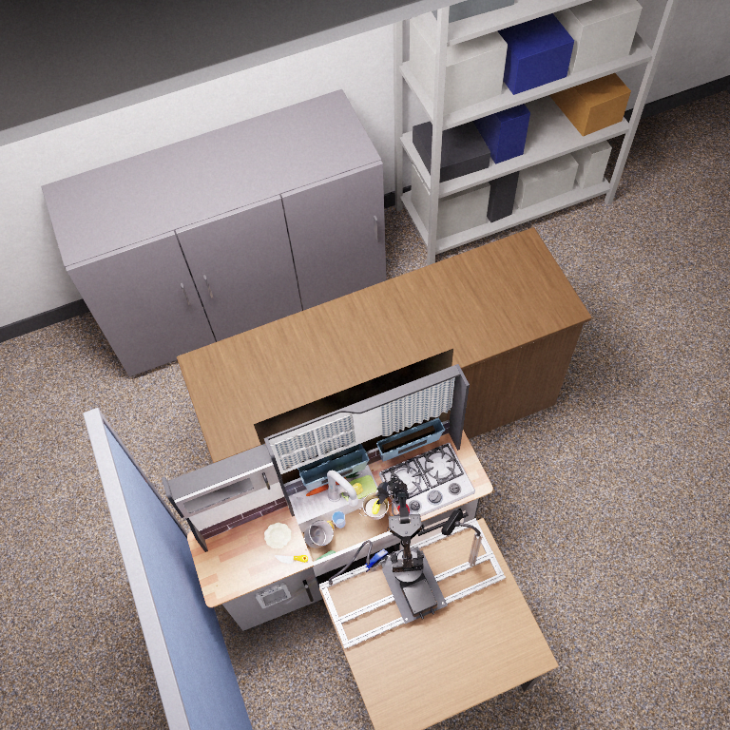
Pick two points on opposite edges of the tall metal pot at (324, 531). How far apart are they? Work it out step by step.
Physical size ≈ 10.6 cm
Opposite edges: (305, 541), (331, 527)
Size in pixels = √((331 − 305)² + (541 − 527)²) = 30 px
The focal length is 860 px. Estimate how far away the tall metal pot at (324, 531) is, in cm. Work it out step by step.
Depth = focal length × physical size ÷ size in pixels = 860 × 10.6 ÷ 30 = 303.9 cm
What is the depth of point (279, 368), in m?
3.16
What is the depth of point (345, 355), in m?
3.17
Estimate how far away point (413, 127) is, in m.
3.87
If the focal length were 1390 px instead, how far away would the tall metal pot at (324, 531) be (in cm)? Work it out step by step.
Depth = focal length × physical size ÷ size in pixels = 1390 × 10.6 ÷ 30 = 491.1 cm
